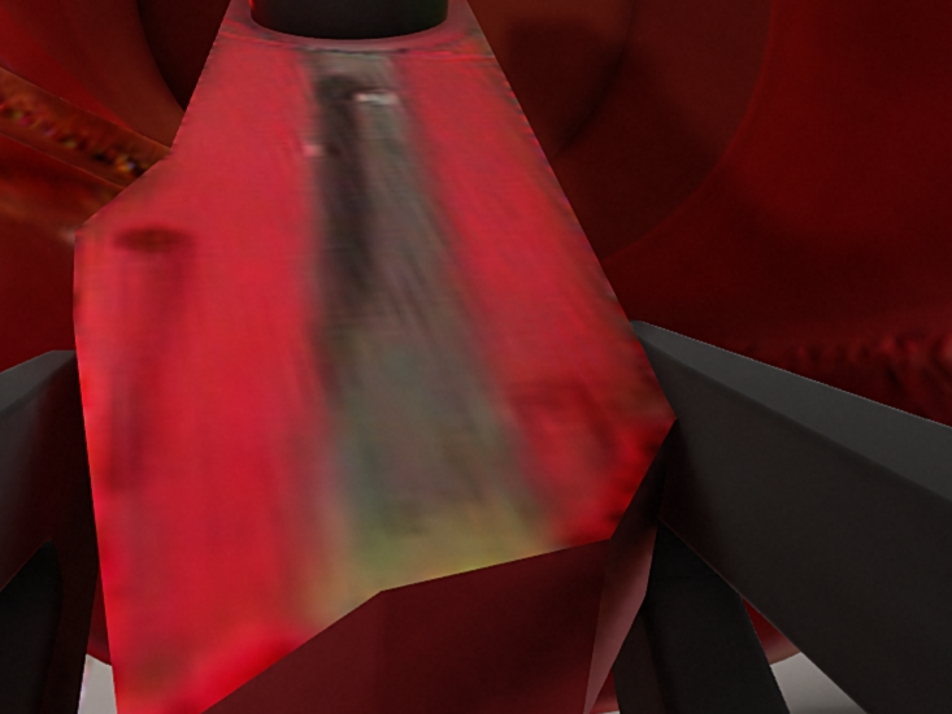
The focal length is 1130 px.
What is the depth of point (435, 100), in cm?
10.9
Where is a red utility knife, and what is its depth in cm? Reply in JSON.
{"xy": [388, 249], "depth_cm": 8.1}
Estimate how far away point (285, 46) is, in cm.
12.5
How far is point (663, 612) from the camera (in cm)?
6.9
